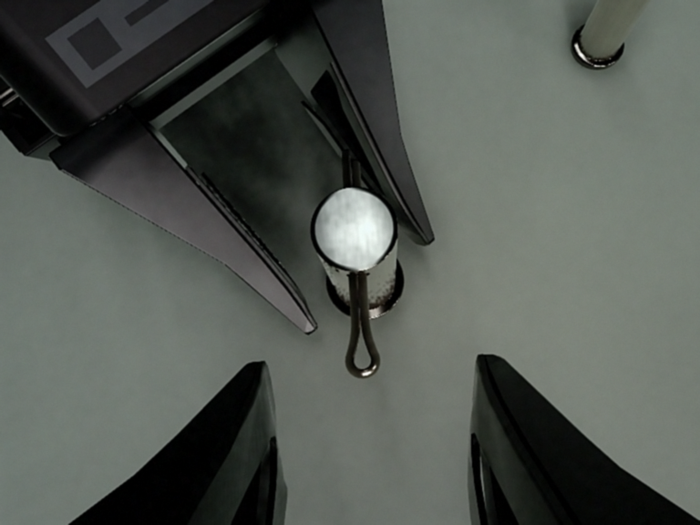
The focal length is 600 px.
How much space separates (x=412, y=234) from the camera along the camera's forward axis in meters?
0.181

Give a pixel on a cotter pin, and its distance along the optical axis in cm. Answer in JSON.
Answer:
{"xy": [361, 284], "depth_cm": 13.5}

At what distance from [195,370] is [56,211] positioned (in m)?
0.076

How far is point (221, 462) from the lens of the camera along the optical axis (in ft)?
0.218

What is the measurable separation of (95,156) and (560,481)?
0.114 m

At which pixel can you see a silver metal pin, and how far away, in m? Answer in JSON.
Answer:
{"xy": [365, 238], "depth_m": 0.133}

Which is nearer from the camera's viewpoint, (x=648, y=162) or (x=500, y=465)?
(x=500, y=465)

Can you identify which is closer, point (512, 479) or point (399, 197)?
point (512, 479)

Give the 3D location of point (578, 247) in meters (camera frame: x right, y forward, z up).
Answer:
(0.074, 0.195, 0.005)

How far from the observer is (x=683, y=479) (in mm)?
178

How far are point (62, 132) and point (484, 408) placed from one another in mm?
68

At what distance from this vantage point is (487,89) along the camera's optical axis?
0.687 feet

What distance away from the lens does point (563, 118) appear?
0.205 metres

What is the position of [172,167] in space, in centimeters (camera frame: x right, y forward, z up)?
(-4.1, 13.9, 2.2)

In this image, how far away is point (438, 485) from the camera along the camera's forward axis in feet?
0.596

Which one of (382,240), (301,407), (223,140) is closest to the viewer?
(382,240)

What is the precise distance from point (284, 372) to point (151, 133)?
0.090 m

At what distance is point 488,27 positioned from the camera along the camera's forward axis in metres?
0.215

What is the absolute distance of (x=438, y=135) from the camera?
207 mm
